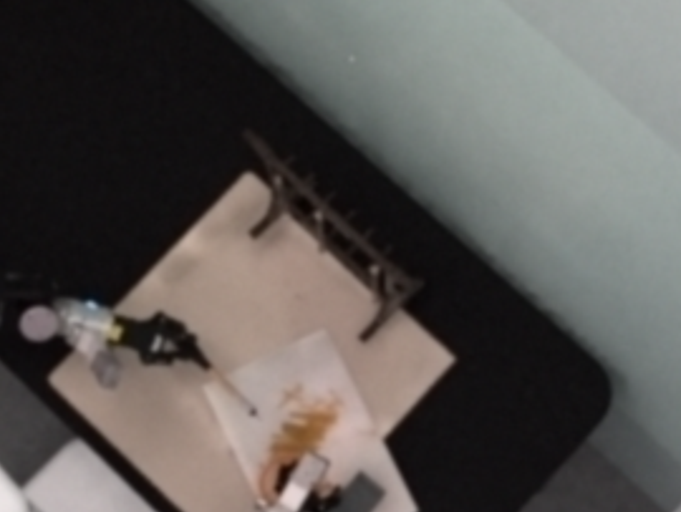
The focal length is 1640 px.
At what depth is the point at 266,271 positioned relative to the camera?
9.174 feet

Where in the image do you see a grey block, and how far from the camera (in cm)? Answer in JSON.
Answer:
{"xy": [354, 498], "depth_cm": 266.3}

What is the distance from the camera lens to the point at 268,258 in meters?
2.801

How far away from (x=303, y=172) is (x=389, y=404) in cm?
42.9

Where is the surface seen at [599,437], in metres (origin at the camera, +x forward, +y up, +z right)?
(3.346, -0.370, 0.525)

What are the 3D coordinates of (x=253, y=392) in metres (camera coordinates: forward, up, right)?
(2.747, -0.229, -0.146)

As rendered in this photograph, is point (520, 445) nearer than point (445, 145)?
No

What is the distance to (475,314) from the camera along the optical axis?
277.2 centimetres

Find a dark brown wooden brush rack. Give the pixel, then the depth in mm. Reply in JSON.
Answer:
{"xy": [392, 273], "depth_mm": 2418}

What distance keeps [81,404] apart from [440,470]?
0.613 meters

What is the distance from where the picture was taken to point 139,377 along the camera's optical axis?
276.0cm

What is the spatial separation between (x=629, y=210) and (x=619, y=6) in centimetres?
50.3

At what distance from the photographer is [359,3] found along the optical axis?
7.387 ft

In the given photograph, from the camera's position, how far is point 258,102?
286.8cm

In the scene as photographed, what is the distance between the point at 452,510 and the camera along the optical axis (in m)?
2.698

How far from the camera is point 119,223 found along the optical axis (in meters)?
2.825

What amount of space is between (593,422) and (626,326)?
0.276 meters

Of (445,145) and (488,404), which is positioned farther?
(488,404)
